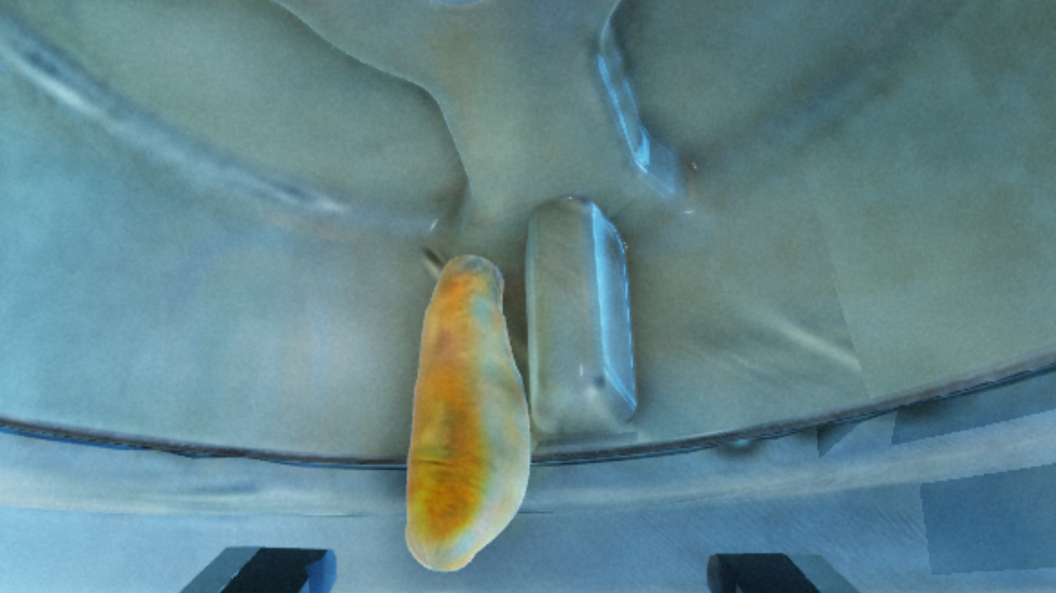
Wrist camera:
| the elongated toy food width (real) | 31 mm |
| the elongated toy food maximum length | 87 mm |
